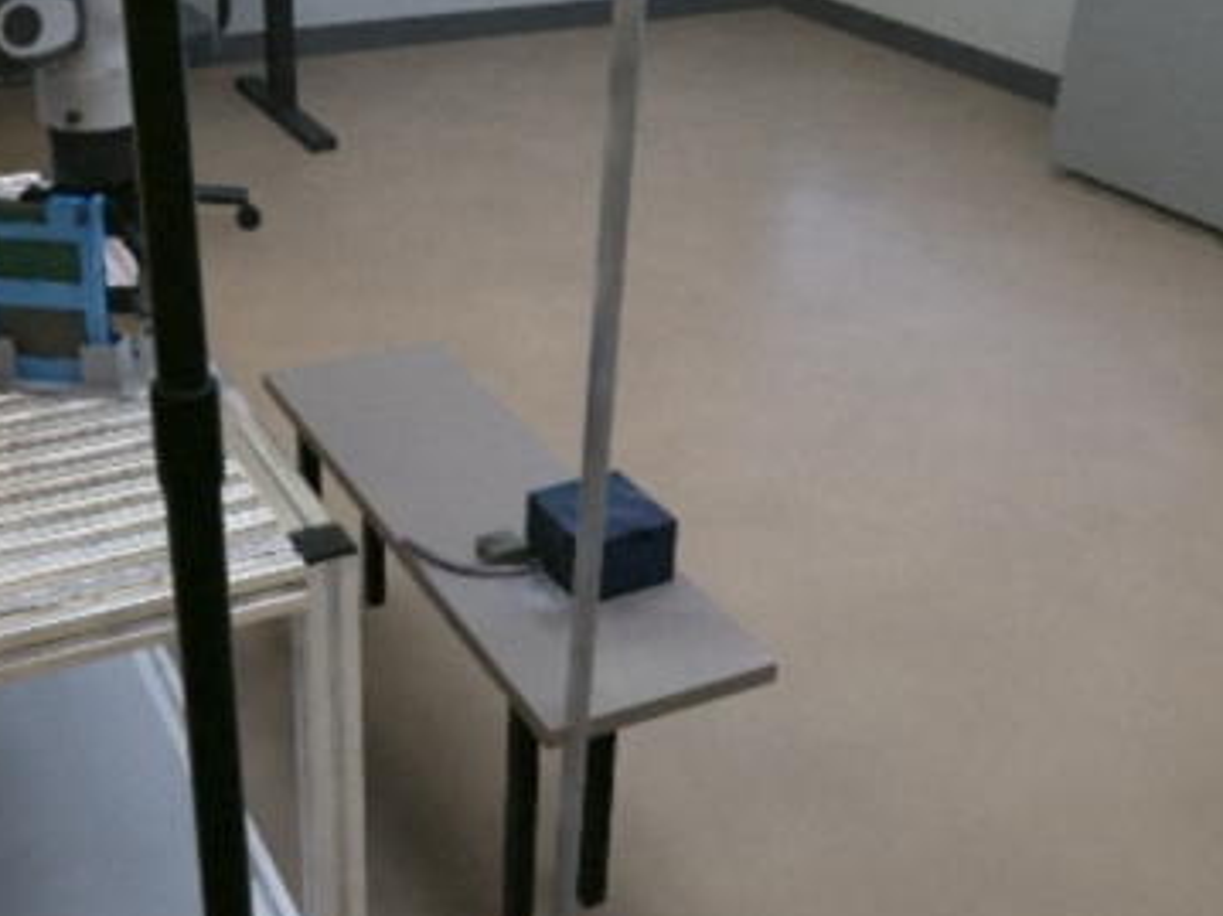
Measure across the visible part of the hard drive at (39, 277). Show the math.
Physical span ≈ 15.8 cm
Edge pixels: (35, 200), (45, 381)
Span in the image = √((45 - 35)² + (381 - 200)²) = 181 px
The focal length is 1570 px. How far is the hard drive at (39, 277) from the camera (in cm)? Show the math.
Depth = focal length × physical span / span in the image = 1570 × 15.8 / 181 = 137.0 cm
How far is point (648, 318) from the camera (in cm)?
309.5
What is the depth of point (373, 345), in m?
2.967
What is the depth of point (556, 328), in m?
3.046
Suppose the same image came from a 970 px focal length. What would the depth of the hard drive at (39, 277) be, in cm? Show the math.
Depth = focal length × physical span / span in the image = 970 × 15.8 / 181 = 84.7 cm
